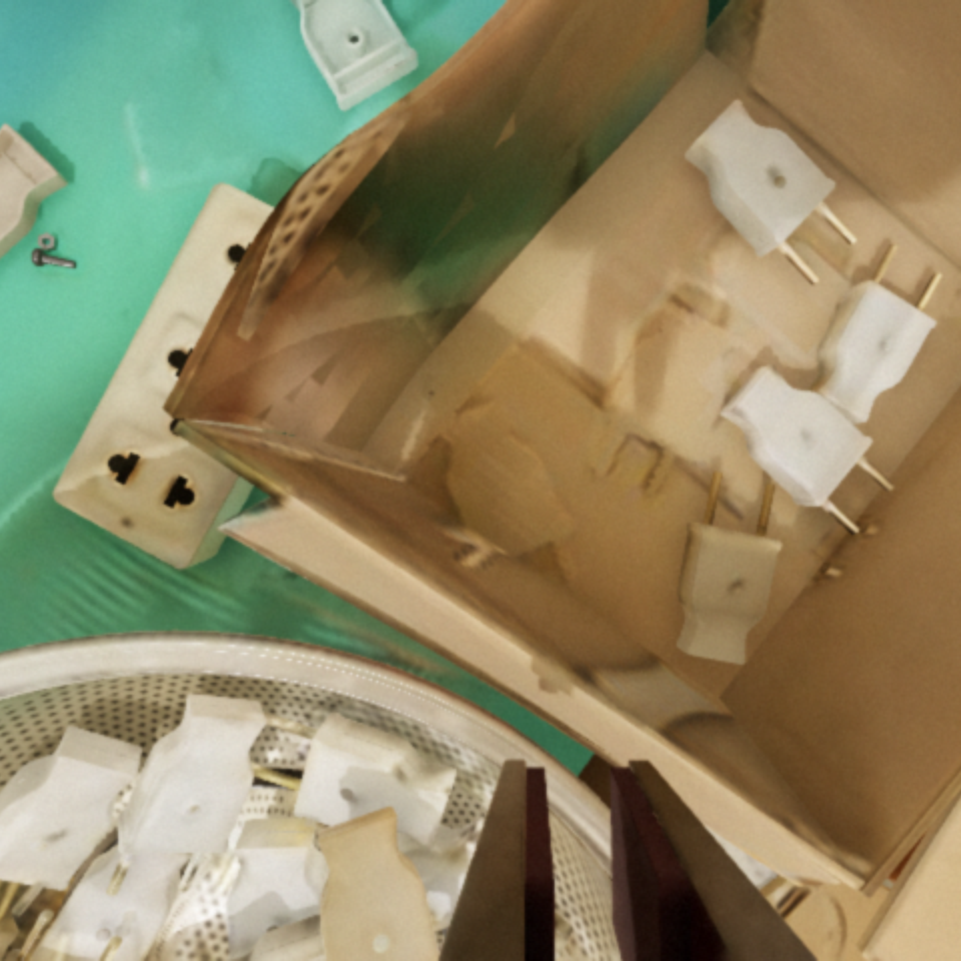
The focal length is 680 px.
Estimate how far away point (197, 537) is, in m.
0.191
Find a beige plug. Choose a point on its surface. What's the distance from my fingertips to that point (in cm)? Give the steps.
Where the fingertips would meet: pixel (578, 843), depth ≈ 10.7 cm
Beige plug: pixel (735, 593), depth ≈ 22.0 cm
Ahead = object depth - fingertip depth = 22.0 - 10.7 = 11.3 cm
Right of the fingertips ≈ 5.9 cm
Down from the fingertips ≈ -2.1 cm
Total distance = sqrt(ahead^2 + right^2 + down^2) = sqrt(11.3^2 + 5.9^2 + (-2.1)^2) = 12.9 cm
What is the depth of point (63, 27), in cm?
21.0
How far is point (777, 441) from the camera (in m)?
0.221
